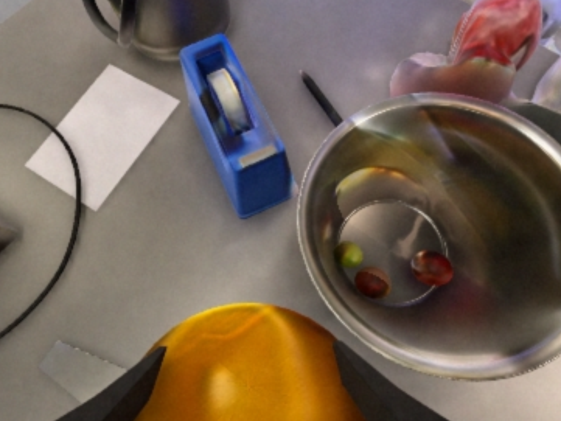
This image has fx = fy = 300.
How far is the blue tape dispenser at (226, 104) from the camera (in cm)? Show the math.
Actual size: about 15.3 cm
Endpoints: (198, 42), (272, 206)
Apparent size = sqrt((272 - 198)^2 + (206 - 42)^2) = 180 px
Distance from the camera = focal length * actual size / apparent size = 300 * 15.3 / 180 = 25.5 cm
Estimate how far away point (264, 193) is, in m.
0.27
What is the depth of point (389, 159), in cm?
25.4
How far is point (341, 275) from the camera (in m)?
0.28
